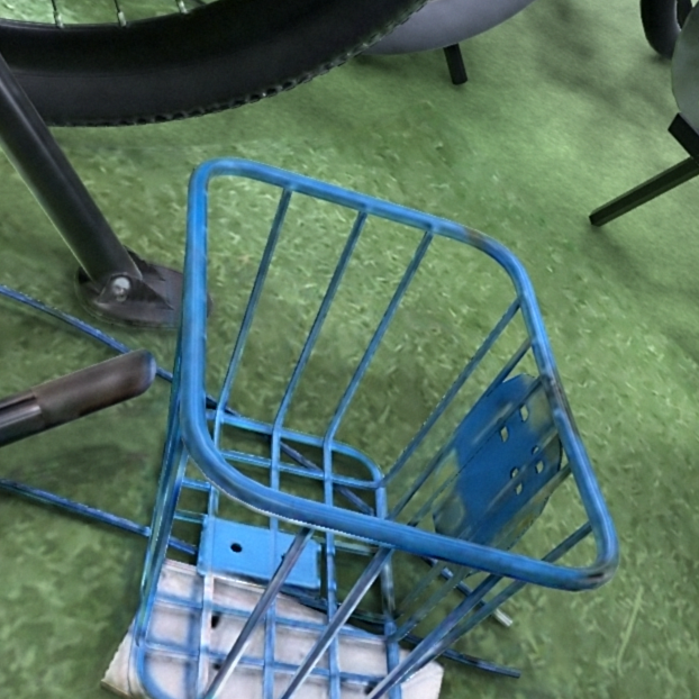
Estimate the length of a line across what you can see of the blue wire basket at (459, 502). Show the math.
Actual span ≈ 19.0 cm
Edge pixels: (165, 436), (601, 491)
Span in pixels = √((601 − 165)² + (491 − 436)²) = 439 px
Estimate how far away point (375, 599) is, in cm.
61.6
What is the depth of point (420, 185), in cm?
104.3
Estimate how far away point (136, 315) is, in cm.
71.0
